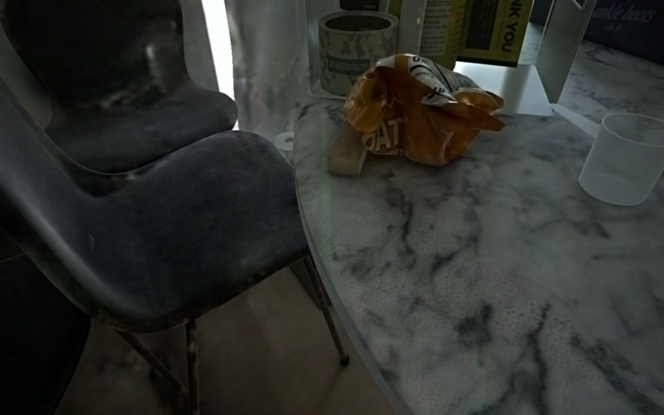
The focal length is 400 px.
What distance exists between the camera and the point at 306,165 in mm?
330

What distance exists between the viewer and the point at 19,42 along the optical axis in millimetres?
1024

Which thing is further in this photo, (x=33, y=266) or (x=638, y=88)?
(x=33, y=266)

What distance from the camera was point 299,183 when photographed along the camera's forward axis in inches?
12.22

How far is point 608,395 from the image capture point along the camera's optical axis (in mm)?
180

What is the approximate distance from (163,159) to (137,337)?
494 mm

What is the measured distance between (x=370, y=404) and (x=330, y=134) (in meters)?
0.756

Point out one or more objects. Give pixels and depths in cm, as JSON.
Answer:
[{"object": "block", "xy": [345, 155], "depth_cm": 31.1}, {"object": "chair", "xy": [199, 203], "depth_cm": 80.0}, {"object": "clear plastic scoop", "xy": [630, 174], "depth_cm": 26.6}]

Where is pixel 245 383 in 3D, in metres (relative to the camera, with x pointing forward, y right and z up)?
(0.960, -0.207, -0.419)

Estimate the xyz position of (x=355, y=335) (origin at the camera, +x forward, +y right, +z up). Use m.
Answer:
(0.213, 0.012, -0.068)

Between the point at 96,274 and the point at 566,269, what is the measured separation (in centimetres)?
58.3

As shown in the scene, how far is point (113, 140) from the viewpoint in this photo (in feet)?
3.126

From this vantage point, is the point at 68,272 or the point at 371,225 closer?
the point at 371,225

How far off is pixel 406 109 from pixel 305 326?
0.891 metres

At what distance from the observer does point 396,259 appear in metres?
0.247

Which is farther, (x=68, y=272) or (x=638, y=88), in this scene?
(x=68, y=272)

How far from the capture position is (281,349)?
1029 millimetres

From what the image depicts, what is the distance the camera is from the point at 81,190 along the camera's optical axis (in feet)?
2.439
